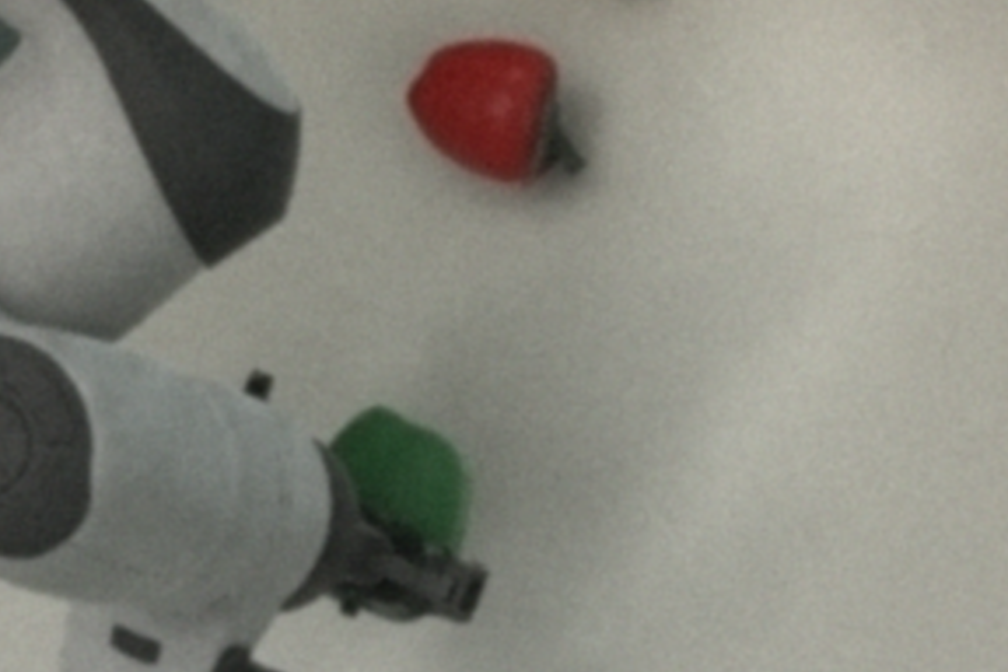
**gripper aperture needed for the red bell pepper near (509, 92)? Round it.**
7 cm.

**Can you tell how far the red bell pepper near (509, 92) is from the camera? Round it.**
100 cm.

